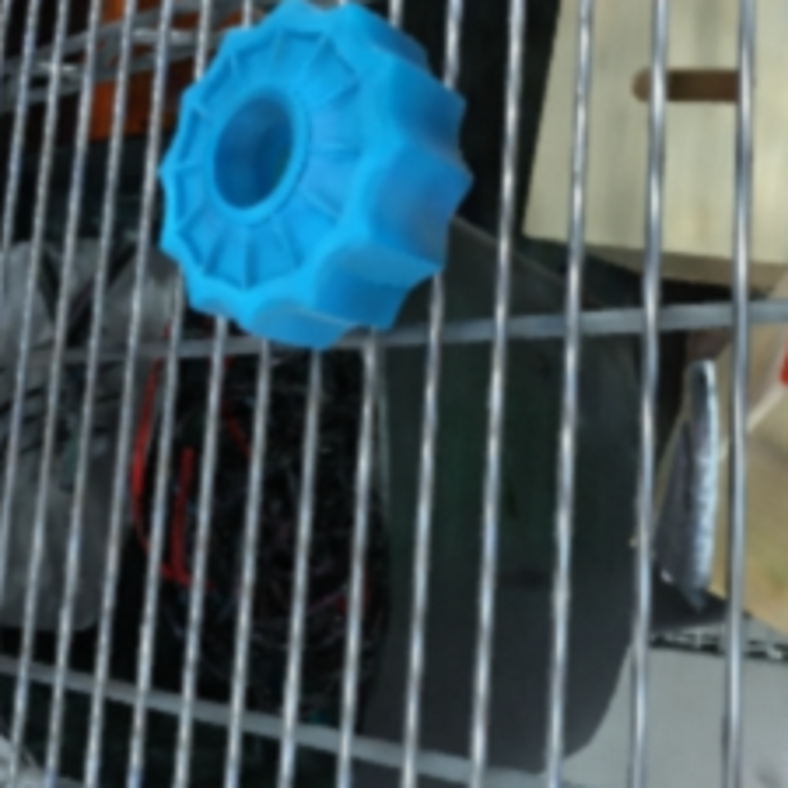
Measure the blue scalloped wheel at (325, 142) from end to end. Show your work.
Actual size ≈ 8.0 cm
Edge pixels: (261, 336), (369, 11)
Apparent size = √((369 - 261)² + (336 - 11)²) = 342 px
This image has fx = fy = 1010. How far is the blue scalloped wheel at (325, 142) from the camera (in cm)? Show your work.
Depth = focal length × actual size / apparent size = 1010 × 8.0 / 342 = 23.6 cm
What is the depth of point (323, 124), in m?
0.230
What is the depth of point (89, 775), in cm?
30.0
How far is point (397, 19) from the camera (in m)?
0.273
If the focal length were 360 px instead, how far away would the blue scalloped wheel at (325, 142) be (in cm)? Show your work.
Depth = focal length × actual size / apparent size = 360 × 8.0 / 342 = 8.4 cm
